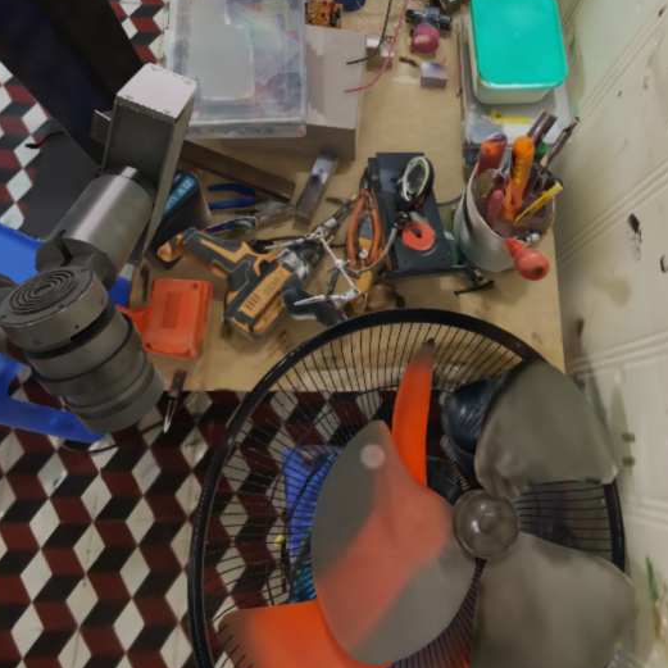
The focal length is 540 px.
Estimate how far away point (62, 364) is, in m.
0.31
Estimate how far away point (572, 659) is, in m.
0.57
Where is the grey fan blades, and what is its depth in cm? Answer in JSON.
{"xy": [563, 639], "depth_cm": 57.2}
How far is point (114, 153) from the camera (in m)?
0.41
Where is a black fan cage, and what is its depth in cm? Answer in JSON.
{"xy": [308, 348], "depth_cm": 56.9}
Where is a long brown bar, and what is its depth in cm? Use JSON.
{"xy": [283, 191], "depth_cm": 73.2}
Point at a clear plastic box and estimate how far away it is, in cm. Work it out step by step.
Location: (242, 44)
Endpoints: (164, 48), (306, 48)
Size in the image = 306 - 164 = 142 px
Actual size ≈ 17.0 cm
Depth = focal length × actual size / size in the image = 540 × 17.0 / 142 = 64.6 cm
